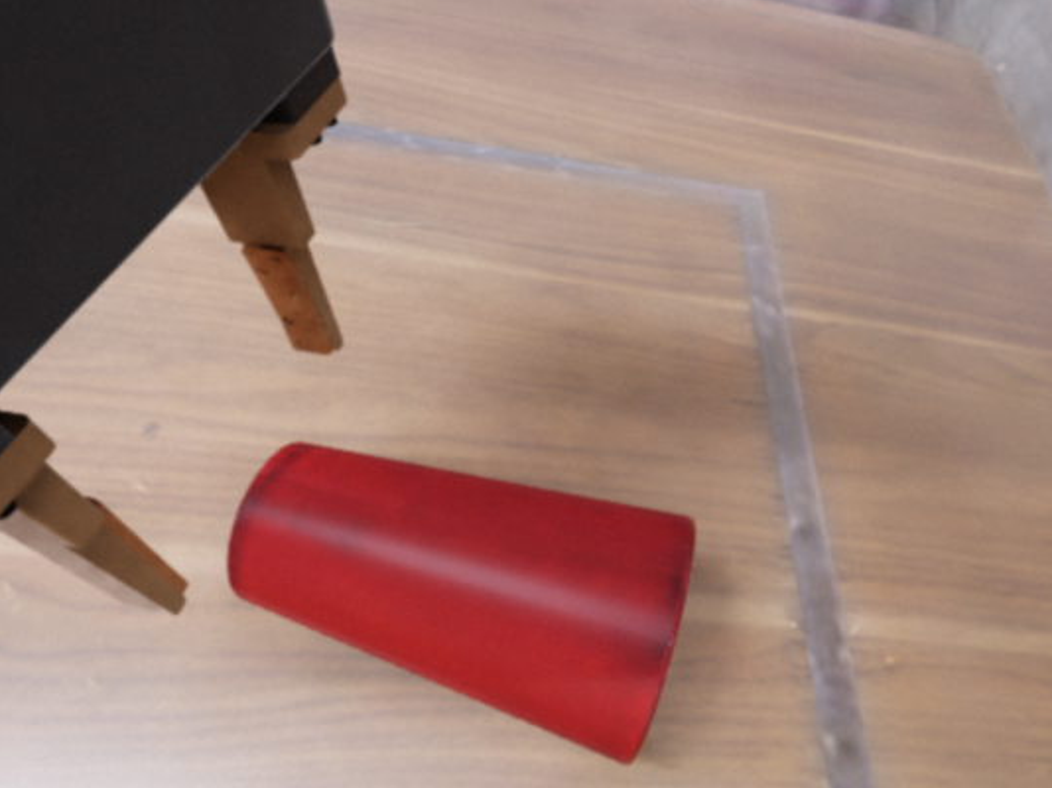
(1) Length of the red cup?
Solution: 5.3 inches.
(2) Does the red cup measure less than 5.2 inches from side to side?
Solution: Yes.
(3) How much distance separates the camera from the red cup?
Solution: 7.7 inches.
